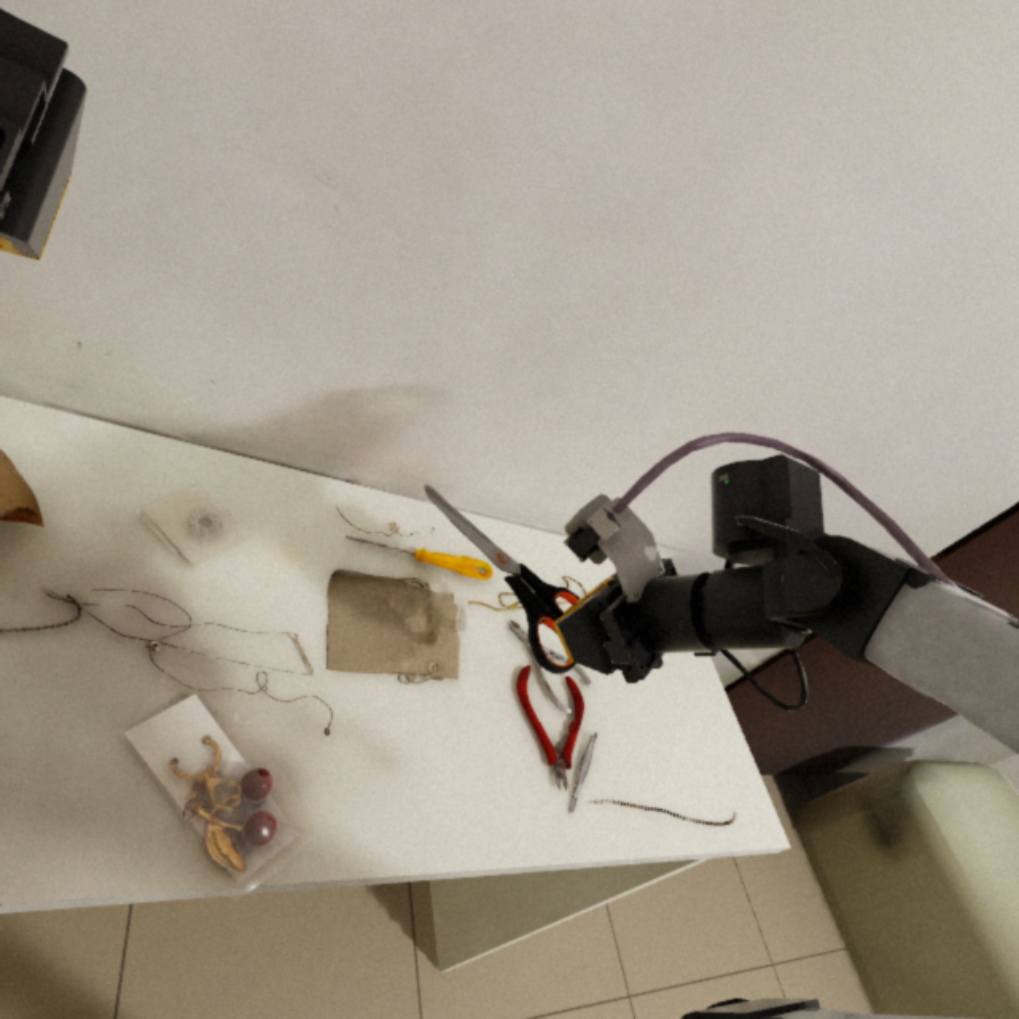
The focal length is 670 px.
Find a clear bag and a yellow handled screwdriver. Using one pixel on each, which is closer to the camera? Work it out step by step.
Clear bag: pixel (204, 538), depth ≈ 55.3 cm
Yellow handled screwdriver: pixel (454, 564), depth ≈ 68.6 cm
Depths: 55.3 < 68.6
Closer to the camera: clear bag
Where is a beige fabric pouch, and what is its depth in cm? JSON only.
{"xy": [398, 634], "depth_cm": 60.6}
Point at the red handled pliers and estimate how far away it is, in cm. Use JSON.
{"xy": [545, 739], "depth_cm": 61.5}
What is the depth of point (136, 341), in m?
0.530
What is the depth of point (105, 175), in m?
0.436
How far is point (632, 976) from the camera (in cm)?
133.3
